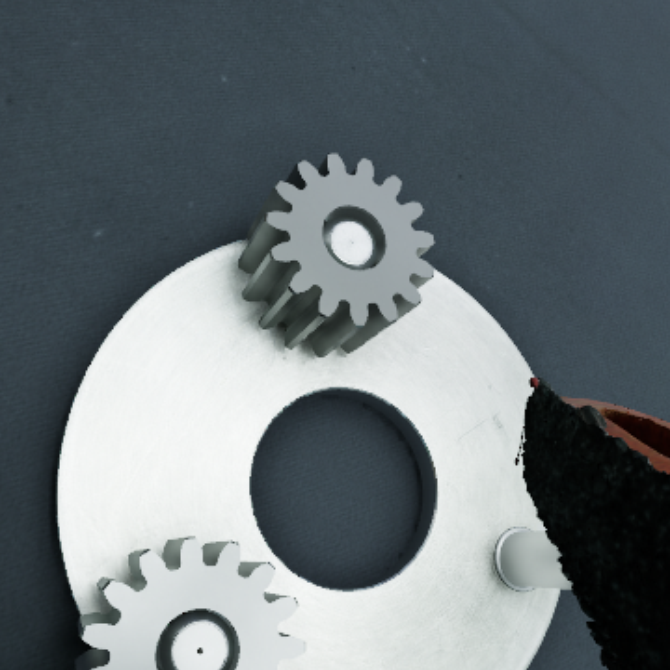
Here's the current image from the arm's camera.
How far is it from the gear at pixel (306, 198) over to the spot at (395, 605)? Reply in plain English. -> The distance separating the gear at pixel (306, 198) and the spot at (395, 605) is roughly 3.9 inches.
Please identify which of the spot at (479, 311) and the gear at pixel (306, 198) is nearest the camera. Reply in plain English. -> Comparing how far the spot at (479, 311) and the gear at pixel (306, 198) are from the camera, the nearer is the gear at pixel (306, 198).
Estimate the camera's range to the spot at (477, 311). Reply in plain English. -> The range from the camera to the spot at (477, 311) is 7.8 inches.
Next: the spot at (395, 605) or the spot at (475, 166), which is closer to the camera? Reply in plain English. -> Between the spot at (395, 605) and the spot at (475, 166), the lens is nearest to the spot at (395, 605).
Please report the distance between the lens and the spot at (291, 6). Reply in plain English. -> Looking through the camera, the spot at (291, 6) is about 8.5 inches away.
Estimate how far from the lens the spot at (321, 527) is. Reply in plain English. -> Looking through the camera, the spot at (321, 527) is about 6.6 inches away.
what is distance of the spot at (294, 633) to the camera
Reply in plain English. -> The spot at (294, 633) is at a depth of 5.9 inches.
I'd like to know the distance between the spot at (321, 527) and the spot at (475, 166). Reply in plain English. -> The direct distance between the spot at (321, 527) and the spot at (475, 166) works out to 5.0 inches.
